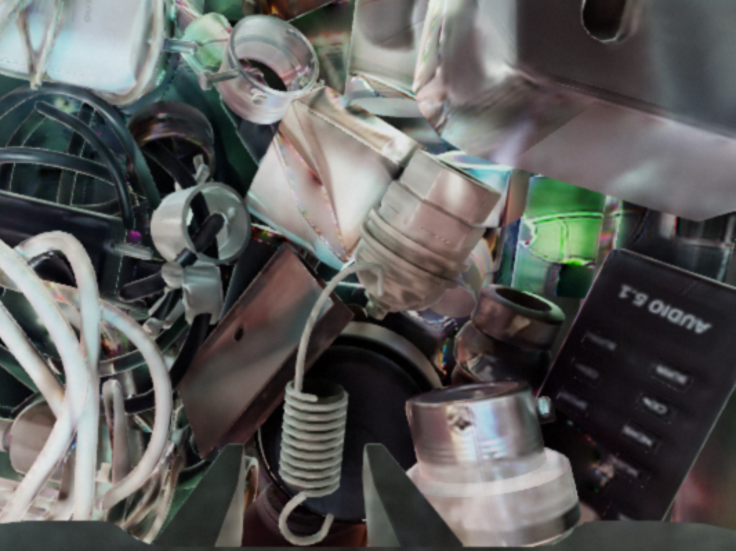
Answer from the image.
Question: wrist camera vertical offset from the gripper's centerline to the dark cylindrical fitting at pixel x=515, y=319
Answer in centimeters. Answer in JSON. Use signs: + is down.
Answer: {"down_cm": -1.1}

Question: what correction lines the end effector up with pixel x=695, y=312? horizontal and vertical
Answer in centimeters. Answer in JSON. Use signs: + is left and down.
Answer: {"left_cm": -10.3, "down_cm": -2.3}

Question: Operator check: the dark cylindrical fitting at pixel x=515, y=319 left or right of TCP? Answer in JSON.
Answer: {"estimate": "right"}

Question: In the image from the wrist camera, what shift lines the gripper up on pixel x=700, y=235 in centimeters? Answer in JSON. Count left and down as positive.
Answer: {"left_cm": -11.8, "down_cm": -3.5}

